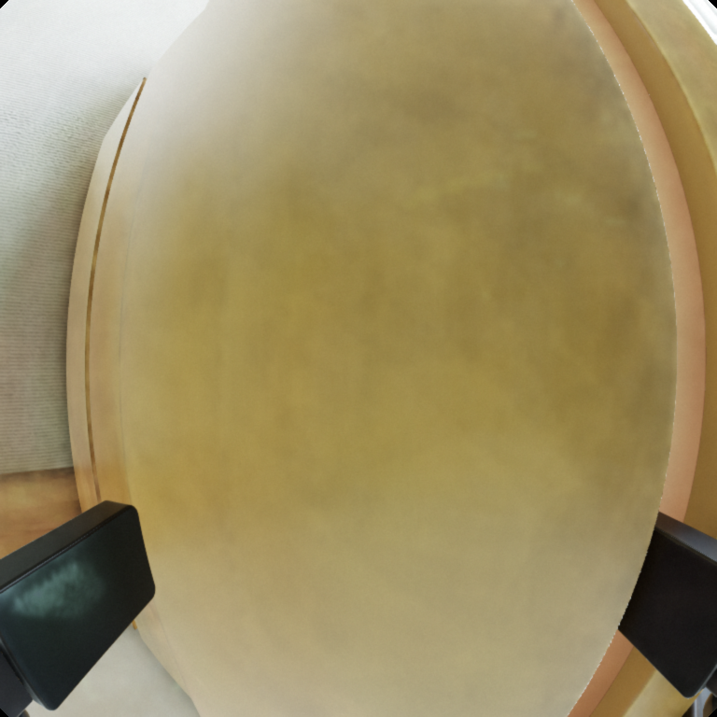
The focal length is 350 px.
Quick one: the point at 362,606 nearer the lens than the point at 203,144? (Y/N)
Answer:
Y.
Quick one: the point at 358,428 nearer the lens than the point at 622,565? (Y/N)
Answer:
N.
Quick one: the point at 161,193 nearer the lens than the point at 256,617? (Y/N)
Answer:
N.
